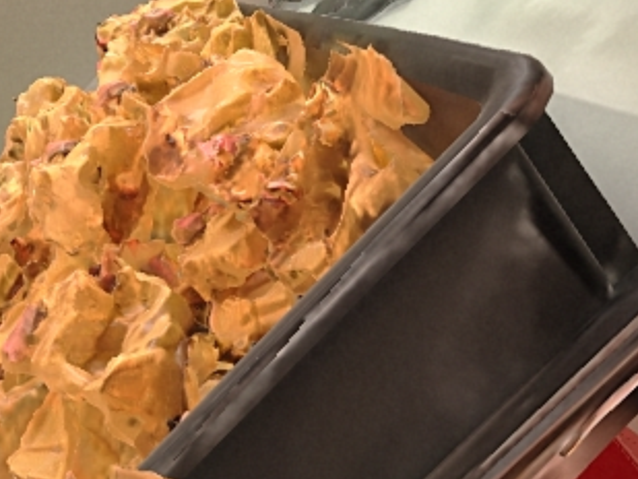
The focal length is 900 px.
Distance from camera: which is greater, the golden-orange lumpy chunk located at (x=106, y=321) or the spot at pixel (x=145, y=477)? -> The golden-orange lumpy chunk located at (x=106, y=321).
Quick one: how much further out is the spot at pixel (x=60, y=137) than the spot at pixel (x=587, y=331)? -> Approx. 196 millimeters.
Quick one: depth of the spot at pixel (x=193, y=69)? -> Approx. 504 millimeters.
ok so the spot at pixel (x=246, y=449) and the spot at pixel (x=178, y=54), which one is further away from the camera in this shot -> The spot at pixel (x=178, y=54).
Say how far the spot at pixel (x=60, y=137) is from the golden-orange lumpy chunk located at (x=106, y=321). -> Approx. 143 millimeters.
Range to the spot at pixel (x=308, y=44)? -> Approx. 462 millimeters.
